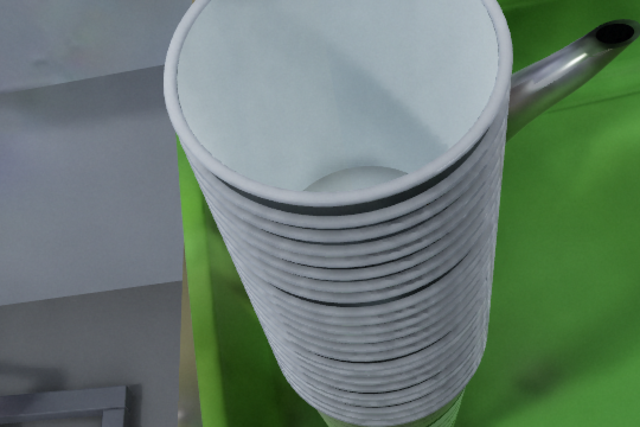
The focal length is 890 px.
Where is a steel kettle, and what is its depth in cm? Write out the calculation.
Location: (574, 63)
Edges: (550, 54), (577, 89)
Size in the image = sqrt((577 - 550)^2 + (89 - 54)^2) = 44 px
Real size: about 1.8 cm
Distance = focal length * real size / size in the image = 890 * 1.8 / 44 = 36.4 cm
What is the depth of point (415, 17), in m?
0.213
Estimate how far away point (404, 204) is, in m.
0.173
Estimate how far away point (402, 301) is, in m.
0.209
